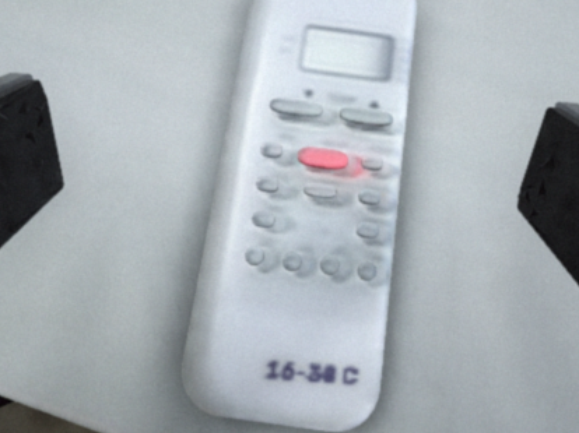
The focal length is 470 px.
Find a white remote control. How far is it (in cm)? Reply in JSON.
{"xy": [288, 147], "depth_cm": 13.2}
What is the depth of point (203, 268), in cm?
12.5
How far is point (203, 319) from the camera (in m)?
0.12
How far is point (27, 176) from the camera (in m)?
0.08
